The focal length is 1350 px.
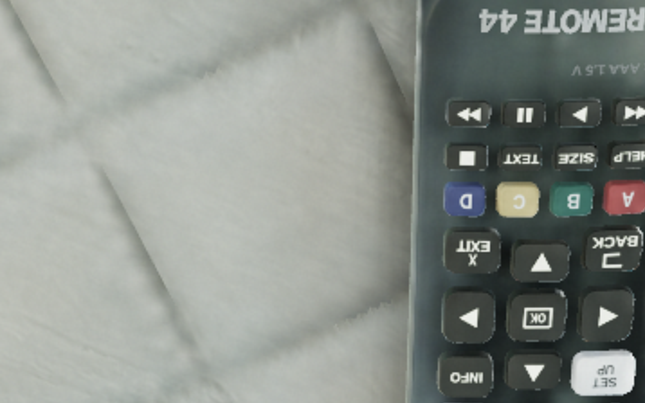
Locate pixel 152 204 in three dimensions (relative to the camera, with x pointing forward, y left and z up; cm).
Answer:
(24.4, 3.1, 0.0)

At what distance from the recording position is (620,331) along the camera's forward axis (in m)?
0.228

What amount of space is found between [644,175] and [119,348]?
10.0 centimetres

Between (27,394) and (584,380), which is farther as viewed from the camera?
(27,394)

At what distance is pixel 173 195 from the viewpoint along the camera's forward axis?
24.3 cm

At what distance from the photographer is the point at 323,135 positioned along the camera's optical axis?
24.1 centimetres

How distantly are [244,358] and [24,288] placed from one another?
0.043m

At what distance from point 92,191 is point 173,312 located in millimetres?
28

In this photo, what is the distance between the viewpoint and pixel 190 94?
0.240 m

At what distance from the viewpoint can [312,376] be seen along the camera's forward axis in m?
0.254

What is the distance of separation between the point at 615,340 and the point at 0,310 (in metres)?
0.111

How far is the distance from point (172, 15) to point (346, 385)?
0.077m

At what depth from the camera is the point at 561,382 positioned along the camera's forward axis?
233 mm

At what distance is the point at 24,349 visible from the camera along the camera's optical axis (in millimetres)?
249

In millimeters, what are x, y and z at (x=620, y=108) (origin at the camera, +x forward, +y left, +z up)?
(218, -47, 15)

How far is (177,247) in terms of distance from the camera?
0.246m

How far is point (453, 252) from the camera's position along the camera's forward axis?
0.224 m

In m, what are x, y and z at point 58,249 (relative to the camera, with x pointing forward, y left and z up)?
(0.245, 0.048, -0.009)
